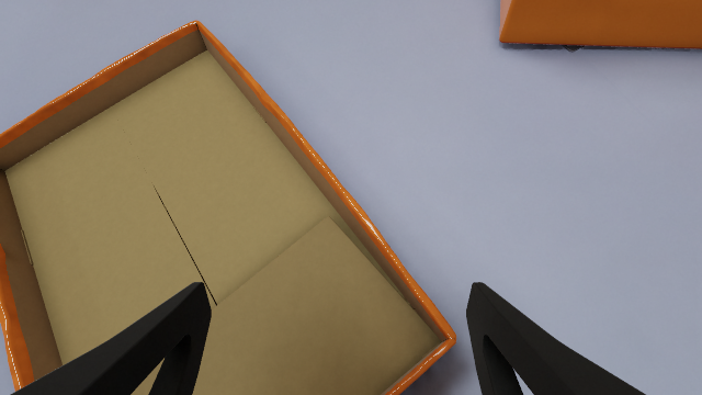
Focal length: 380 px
Give me the range from the camera to the spot at pixel (506,347).

0.089 m

Give me the range from the camera to the spot at pixel (279,289).

0.285 m

Give me the range from the camera to the spot at pixel (53,76).

0.453 m

